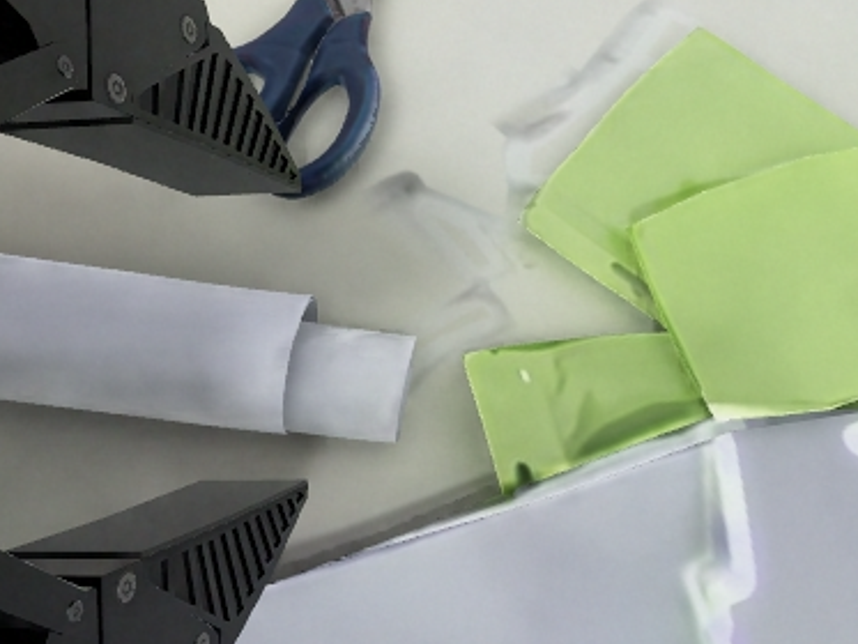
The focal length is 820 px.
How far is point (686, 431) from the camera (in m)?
0.313
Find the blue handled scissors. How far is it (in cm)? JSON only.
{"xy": [353, 1], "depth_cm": 37.9}
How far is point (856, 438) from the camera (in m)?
0.325
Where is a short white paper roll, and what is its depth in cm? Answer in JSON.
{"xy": [113, 316], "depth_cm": 25.9}
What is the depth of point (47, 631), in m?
0.112
